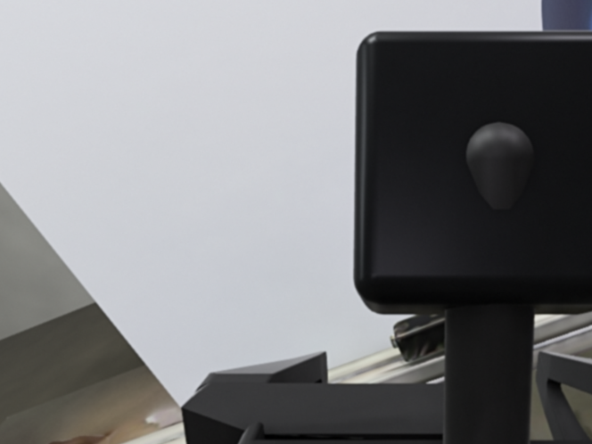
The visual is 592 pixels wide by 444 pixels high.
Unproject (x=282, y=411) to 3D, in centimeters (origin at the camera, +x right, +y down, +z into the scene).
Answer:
(-0.3, 4.6, 11.4)

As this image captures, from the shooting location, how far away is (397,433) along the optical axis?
9.5cm

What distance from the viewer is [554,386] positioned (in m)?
0.165

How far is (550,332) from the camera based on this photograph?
0.323m

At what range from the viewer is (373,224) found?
0.067 metres

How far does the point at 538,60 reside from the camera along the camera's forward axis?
68mm

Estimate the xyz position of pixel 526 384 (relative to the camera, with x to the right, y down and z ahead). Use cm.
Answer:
(3.4, 2.4, 6.4)

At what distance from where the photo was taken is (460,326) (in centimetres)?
6.6

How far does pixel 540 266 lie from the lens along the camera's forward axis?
60 mm

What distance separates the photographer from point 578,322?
1.043 feet

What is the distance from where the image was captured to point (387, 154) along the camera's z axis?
0.069 metres

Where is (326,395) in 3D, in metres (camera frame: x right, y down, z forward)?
(0.008, 0.043, 0.116)
